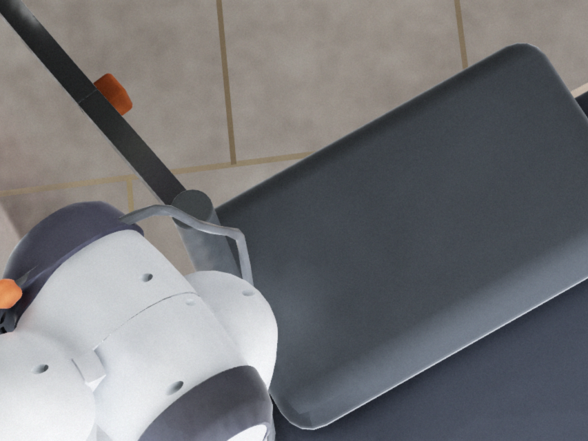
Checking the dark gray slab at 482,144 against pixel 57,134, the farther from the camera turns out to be pixel 57,134.
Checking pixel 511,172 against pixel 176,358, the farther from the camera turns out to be pixel 511,172.
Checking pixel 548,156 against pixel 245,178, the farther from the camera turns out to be pixel 245,178.
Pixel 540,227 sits 2.39 m from the camera.
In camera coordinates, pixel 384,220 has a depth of 2.41 m.
